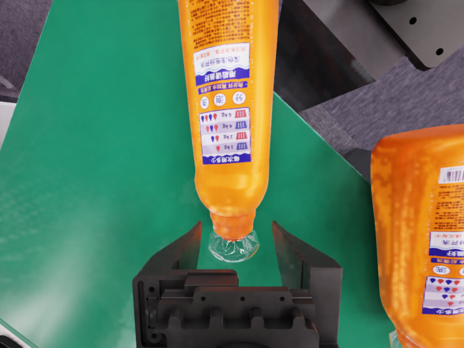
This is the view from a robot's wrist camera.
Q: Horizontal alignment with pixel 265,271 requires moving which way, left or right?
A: right
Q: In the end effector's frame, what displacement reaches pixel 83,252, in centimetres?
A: left: 28.1, down: 10.4, forward: 12.8
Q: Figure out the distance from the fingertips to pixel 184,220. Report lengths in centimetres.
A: 11.8
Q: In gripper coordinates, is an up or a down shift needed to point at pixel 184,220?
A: down
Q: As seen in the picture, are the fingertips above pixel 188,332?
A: yes
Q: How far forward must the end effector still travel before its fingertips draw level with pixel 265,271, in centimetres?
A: 7.5
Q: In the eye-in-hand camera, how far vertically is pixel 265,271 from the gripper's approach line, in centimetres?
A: down: 10.5
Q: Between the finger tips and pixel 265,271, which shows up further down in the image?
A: pixel 265,271
